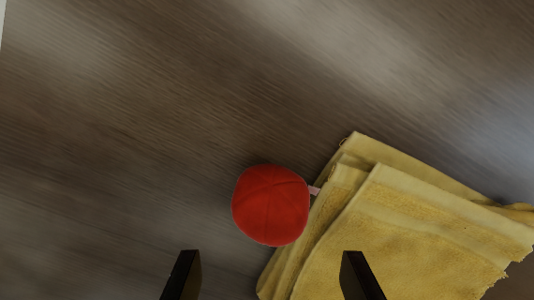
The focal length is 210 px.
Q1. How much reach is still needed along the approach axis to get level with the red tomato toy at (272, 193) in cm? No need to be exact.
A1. About 2cm.

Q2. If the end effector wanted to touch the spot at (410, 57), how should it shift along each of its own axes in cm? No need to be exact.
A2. 9cm right, 9cm up and 7cm forward, gripper frame.

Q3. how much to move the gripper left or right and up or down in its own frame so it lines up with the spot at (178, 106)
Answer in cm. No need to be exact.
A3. The gripper should go 6cm left and 6cm up.

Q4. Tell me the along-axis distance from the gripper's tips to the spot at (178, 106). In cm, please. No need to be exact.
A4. 6cm more.

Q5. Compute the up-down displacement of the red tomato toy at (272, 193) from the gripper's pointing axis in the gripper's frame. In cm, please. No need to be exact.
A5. I'd say 2cm up.

